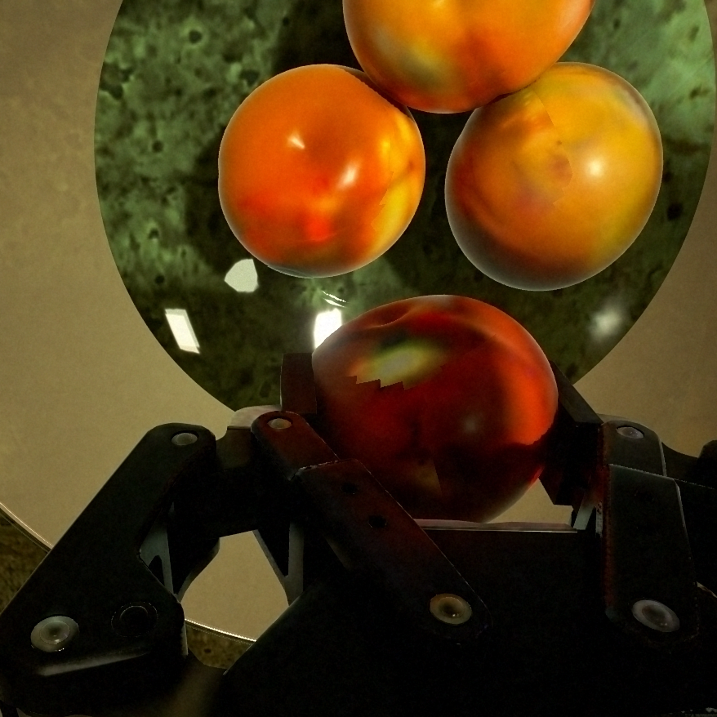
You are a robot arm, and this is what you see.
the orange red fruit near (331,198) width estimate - 2.3 inches.
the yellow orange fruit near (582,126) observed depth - 6.2 inches.
